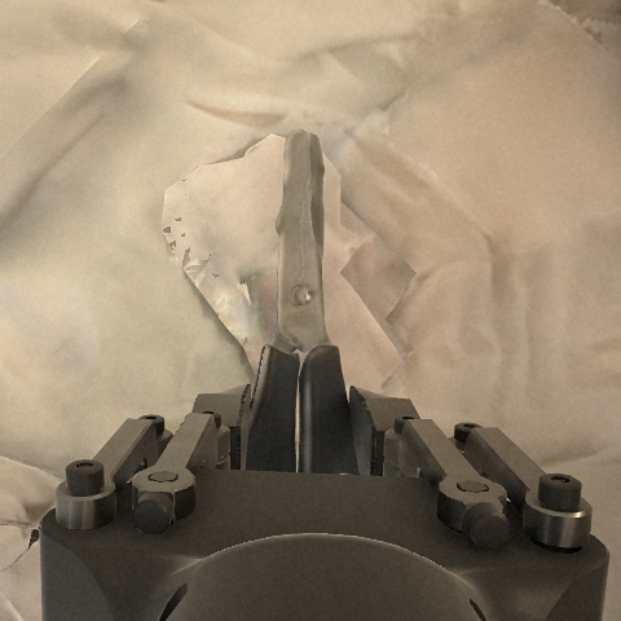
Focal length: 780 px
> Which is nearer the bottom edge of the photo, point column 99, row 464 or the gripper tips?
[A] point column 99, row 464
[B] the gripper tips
A
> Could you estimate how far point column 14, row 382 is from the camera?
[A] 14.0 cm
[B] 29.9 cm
B
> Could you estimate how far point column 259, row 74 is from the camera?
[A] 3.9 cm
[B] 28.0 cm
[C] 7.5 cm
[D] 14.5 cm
B
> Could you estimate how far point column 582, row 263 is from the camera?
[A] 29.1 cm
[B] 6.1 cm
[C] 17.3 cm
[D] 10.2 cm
A
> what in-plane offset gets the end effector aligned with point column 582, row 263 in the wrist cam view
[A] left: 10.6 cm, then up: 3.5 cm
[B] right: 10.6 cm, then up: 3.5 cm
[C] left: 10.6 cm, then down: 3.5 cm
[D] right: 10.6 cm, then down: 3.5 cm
B
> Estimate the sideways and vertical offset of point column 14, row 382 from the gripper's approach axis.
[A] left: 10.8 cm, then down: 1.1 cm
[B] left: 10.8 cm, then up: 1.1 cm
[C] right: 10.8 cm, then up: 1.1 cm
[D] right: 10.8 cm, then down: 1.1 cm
A
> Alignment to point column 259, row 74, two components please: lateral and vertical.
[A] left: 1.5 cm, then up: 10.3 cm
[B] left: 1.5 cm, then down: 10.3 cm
A
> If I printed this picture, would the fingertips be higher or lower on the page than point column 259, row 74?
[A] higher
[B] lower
B
